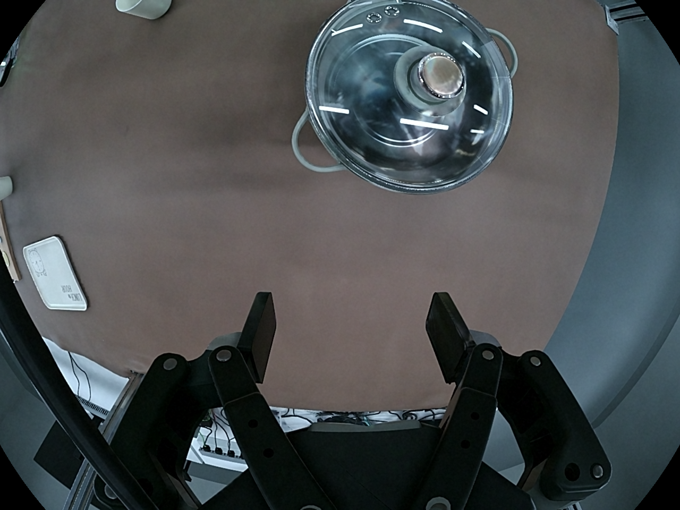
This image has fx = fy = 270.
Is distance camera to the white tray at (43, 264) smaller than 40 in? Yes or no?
yes
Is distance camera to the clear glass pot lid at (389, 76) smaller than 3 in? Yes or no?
no
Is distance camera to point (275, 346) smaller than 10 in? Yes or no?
no
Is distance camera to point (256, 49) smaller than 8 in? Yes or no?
no
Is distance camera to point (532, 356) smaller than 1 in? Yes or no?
no
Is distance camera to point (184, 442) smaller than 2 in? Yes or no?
no
